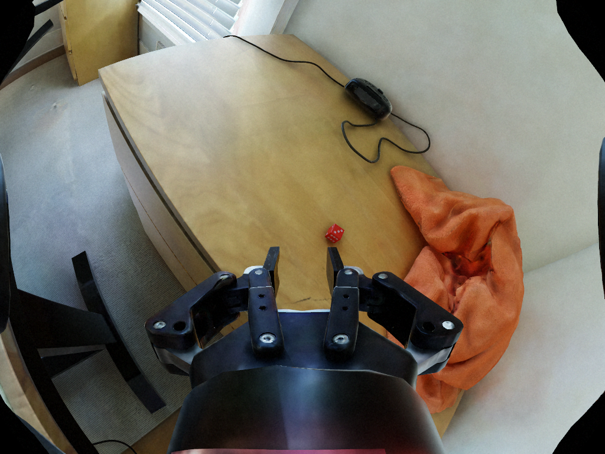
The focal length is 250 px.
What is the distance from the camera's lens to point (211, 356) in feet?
0.246

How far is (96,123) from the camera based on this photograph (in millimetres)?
907

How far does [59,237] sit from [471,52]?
1448 millimetres

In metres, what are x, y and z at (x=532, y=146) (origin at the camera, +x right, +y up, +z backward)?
(0.462, 0.161, -0.319)

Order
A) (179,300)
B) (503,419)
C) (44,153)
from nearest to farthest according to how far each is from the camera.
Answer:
(179,300), (503,419), (44,153)

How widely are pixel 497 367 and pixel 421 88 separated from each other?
600 millimetres

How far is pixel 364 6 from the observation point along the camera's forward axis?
376 millimetres

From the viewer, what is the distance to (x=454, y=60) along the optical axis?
34.2 centimetres

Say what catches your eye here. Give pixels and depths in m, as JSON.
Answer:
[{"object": "black cable", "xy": [383, 138], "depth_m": 0.436}]

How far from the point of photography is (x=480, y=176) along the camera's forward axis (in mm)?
440

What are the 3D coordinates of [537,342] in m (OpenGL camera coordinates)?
(0.453, -0.223, -0.279)

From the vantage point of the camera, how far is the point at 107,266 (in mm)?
750

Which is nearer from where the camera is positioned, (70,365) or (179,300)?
(179,300)

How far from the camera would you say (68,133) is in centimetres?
81.3

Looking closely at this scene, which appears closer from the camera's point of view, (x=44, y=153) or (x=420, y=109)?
(x=420, y=109)

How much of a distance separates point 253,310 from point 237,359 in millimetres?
23

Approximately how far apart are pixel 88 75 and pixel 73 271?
1.230 metres

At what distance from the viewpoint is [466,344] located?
230 mm
